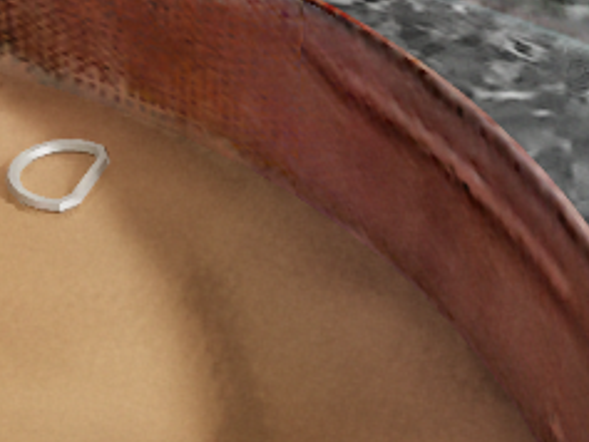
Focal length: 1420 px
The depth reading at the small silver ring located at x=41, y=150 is 177 mm.
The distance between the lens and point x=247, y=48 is 168 mm.
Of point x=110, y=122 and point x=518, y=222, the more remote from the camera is point x=110, y=122.
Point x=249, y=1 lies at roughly 164 mm from the camera.
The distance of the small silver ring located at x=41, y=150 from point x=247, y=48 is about 29 mm.
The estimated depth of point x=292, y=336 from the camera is 153 mm.
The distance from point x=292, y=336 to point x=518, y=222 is 30 mm.
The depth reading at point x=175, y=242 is 166 mm.
